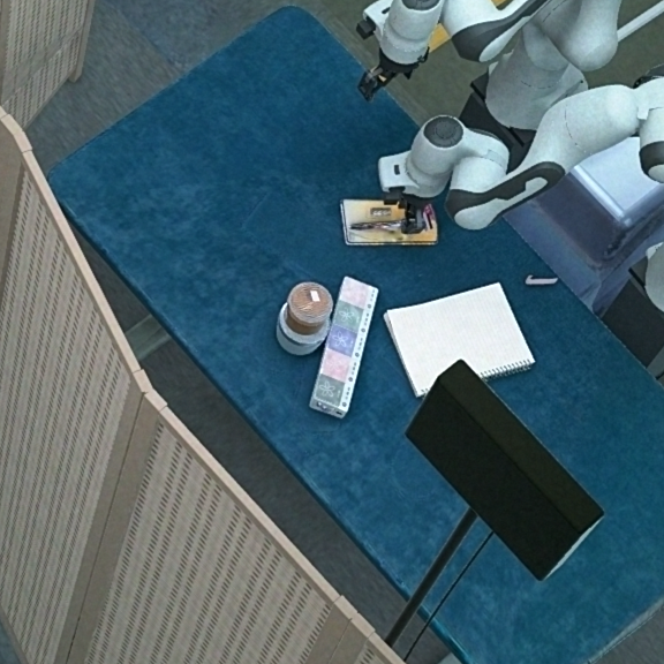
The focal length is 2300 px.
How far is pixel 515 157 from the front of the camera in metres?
4.73

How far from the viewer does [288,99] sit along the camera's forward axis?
180.09 inches

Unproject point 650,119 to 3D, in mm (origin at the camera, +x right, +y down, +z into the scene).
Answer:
(551, -367, 3974)

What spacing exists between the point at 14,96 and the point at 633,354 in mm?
1437

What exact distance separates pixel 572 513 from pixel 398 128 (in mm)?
1759

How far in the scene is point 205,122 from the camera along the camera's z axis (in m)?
4.51

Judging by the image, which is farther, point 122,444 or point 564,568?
point 564,568

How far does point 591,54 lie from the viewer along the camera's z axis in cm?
430.9

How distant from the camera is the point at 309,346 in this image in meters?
4.29

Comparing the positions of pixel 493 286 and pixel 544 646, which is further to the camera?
pixel 493 286

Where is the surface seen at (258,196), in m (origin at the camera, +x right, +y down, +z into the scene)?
(-0.142, -0.263, 4.468)

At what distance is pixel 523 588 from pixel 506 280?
2.070 ft

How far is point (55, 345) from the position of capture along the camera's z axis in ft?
11.69

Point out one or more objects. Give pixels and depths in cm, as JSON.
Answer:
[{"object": "light stand", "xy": [505, 462], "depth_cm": 300.3}, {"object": "white spiral notebook", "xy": [495, 331], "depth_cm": 443.4}]

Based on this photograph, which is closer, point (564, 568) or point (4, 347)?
point (4, 347)

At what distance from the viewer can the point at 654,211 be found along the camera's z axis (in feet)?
15.18

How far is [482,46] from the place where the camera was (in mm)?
4015

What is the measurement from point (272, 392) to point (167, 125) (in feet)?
1.95
